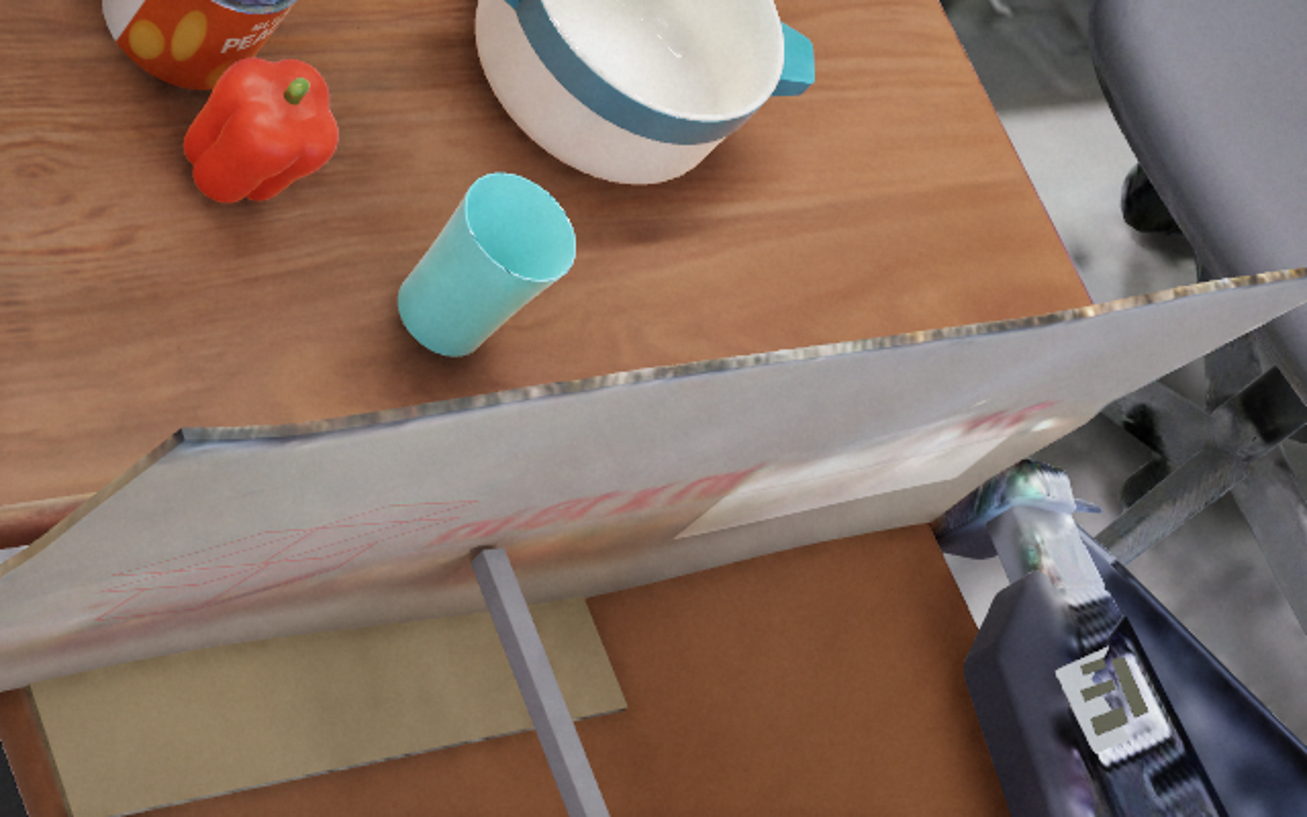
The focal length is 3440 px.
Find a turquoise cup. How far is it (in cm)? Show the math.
Position in the image: (452, 301)
Endpoints: (412, 334), (551, 196)
Size in pixels = sqrt((551 - 412)**2 + (334 - 196)**2) = 196 px
Actual size ~ 7.7 cm
Depth = focal length * actual size / size in pixels = 3440 * 7.7 / 196 = 135.1 cm
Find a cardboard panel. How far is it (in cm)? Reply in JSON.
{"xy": [305, 656], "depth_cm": 138.1}
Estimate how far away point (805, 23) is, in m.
1.576
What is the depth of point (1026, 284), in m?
1.563
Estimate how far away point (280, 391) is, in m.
1.296
